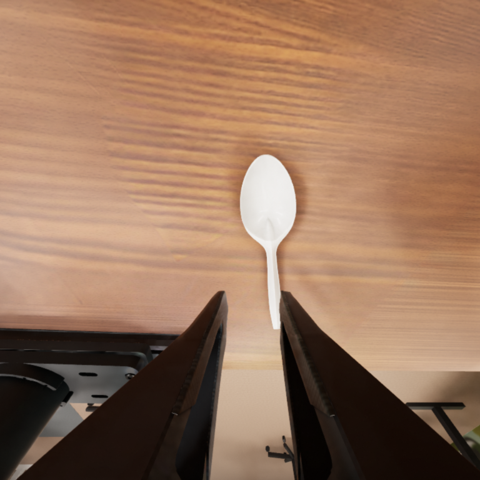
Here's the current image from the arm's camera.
tool tip to the white spoon along axis (inches) = 2
the surface at x=436, y=5 depth (from camera) (inches) = 4
the surface at x=177, y=180 fingertip range (inches) = 4
the surface at x=172, y=323 position wrt fingertips (inches; positive means right and down and forward) = -3, +4, +2
the white spoon lateral side relative to the gripper = right
the surface at x=436, y=5 lateral side relative to the gripper = right
Wrist-cam up/down from the tool axis toward the white spoon = up
